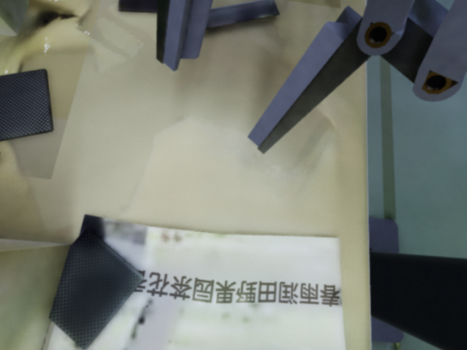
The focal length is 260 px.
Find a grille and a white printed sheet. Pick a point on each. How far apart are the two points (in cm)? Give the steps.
Grille: at (101, 271), depth ≈ 17.1 cm
White printed sheet: at (269, 302), depth ≈ 17.7 cm
Offset across the image ≈ 11.6 cm
Depth offset = 17.7 - 17.1 = 0.6 cm
Straight-line distance = √(offset across the image² + depth offset²) = √(11.6² + 0.6²) = 11.6 cm
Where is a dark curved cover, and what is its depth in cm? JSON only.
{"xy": [244, 10], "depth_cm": 22.6}
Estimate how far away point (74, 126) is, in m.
0.20
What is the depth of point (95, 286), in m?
0.17
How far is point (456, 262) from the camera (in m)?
0.43
